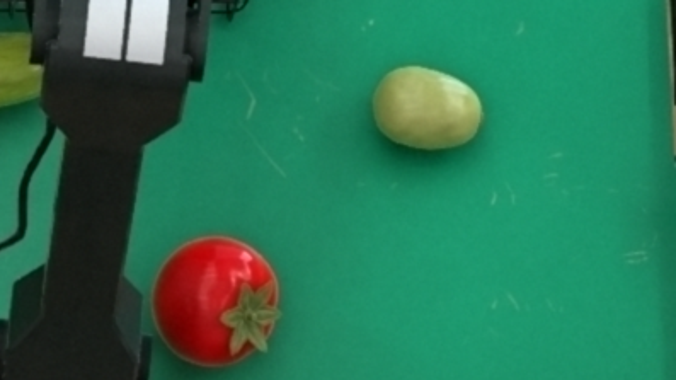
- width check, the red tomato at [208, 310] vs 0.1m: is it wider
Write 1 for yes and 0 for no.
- 0
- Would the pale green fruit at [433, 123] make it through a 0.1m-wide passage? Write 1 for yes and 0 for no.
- 1
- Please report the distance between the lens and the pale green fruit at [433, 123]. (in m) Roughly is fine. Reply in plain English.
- From the viewpoint of this photo, the pale green fruit at [433, 123] is 2.4m away.
